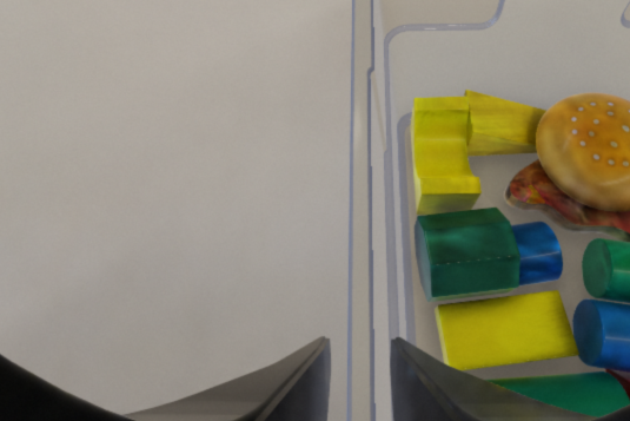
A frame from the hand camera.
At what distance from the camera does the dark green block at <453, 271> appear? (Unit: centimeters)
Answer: 17.5
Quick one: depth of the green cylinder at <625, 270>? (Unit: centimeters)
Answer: 18.2
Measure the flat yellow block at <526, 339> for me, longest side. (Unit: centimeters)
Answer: 6.1
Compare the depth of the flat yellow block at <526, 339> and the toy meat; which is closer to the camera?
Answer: flat yellow block
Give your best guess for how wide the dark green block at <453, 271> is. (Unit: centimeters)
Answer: 4.9
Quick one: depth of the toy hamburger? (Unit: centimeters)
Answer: 20.2
